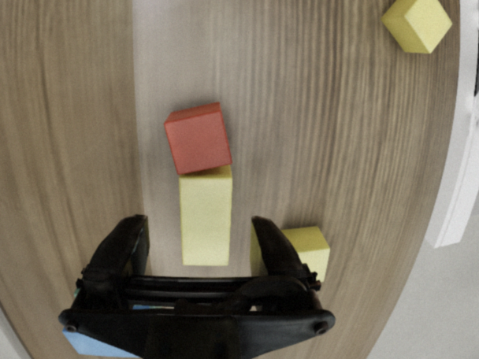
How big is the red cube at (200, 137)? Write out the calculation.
Real size ≈ 2.9 cm
Opposite edges: (169, 145), (225, 132)
Size in pixels = sqrt((225 - 169)^2 + (145 - 132)^2) = 57 px
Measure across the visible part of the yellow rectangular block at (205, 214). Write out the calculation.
Real size ≈ 2.8 cm
Opposite edges: (180, 214), (230, 214)
Size in pixels = 230 - 180 = 50 px
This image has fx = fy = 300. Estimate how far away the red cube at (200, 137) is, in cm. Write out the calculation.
Distance from the camera = focal length * real size / size in pixels = 300 * 2.9 / 57 = 15.3 cm
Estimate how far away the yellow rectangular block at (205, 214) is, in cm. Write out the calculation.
Distance from the camera = focal length * real size / size in pixels = 300 * 2.8 / 50 = 16.8 cm
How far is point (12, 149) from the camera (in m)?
0.184
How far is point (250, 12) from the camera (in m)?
0.158
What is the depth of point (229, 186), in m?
0.156
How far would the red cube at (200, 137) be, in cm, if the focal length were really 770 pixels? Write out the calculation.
Distance from the camera = focal length * real size / size in pixels = 770 * 2.9 / 57 = 39.2 cm
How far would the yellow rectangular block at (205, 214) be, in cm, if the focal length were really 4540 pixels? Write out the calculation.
Distance from the camera = focal length * real size / size in pixels = 4540 * 2.8 / 50 = 254.2 cm
